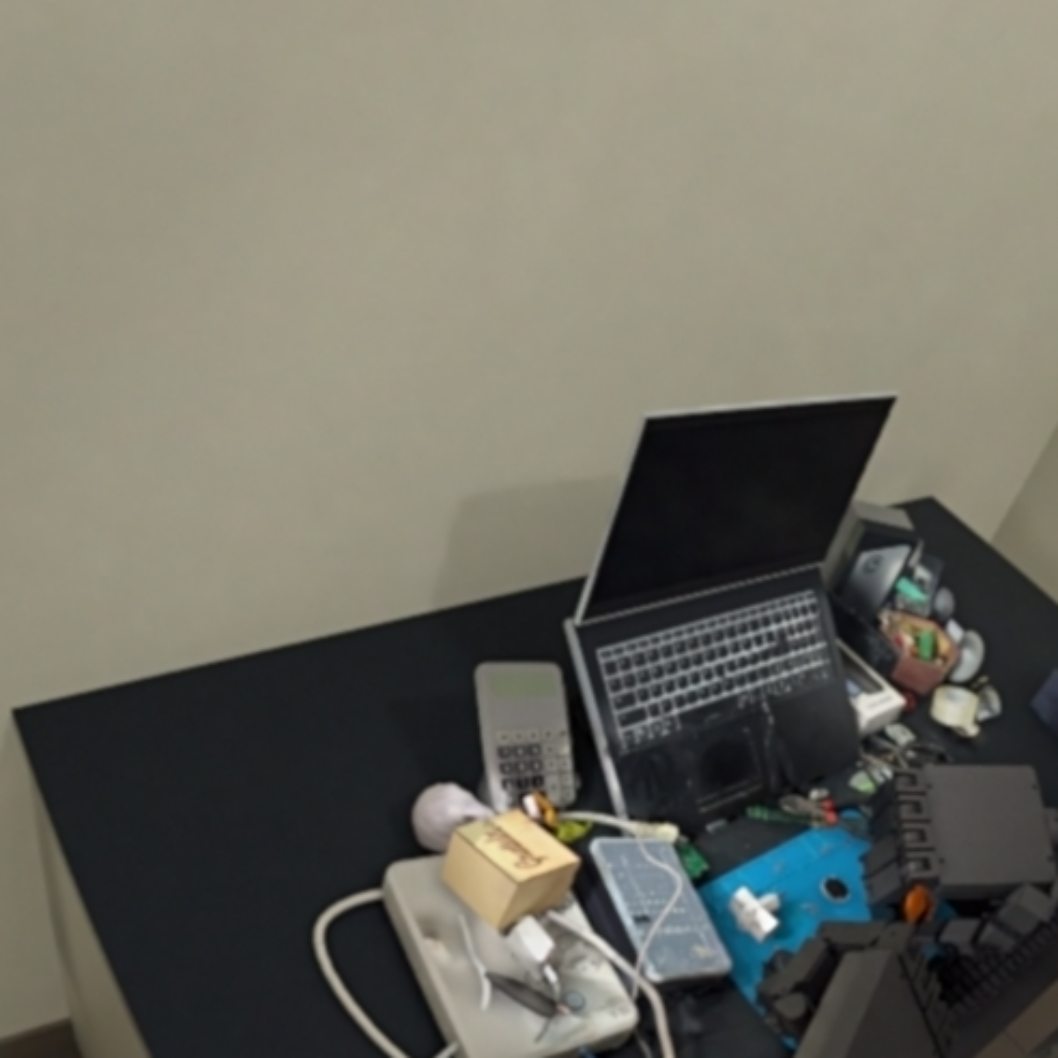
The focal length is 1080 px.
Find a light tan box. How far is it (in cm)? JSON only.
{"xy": [525, 878], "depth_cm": 87.2}
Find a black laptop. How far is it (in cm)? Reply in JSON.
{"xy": [745, 706], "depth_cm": 118.0}
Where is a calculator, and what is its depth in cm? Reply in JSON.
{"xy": [536, 693], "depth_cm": 103.8}
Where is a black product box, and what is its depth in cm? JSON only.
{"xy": [865, 568], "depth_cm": 143.6}
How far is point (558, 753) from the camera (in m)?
1.047
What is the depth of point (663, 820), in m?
1.083
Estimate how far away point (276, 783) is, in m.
1.002
